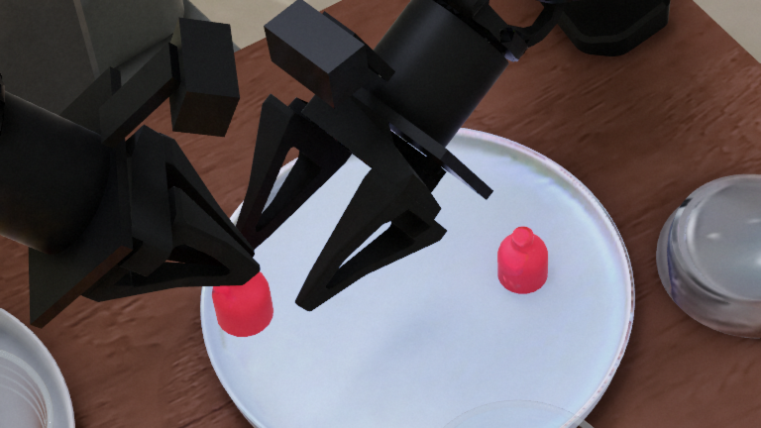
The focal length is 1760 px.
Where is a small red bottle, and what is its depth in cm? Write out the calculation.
Pixel: (529, 267)
Edge pixels: (497, 260), (547, 260)
Apparent size = 547 − 497 = 50 px
Actual size ≈ 2.8 cm
Depth = focal length × actual size ÷ apparent size = 1760 × 2.8 ÷ 50 = 98.6 cm
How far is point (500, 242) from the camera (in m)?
0.997
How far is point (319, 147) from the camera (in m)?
0.871
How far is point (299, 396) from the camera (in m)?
0.941
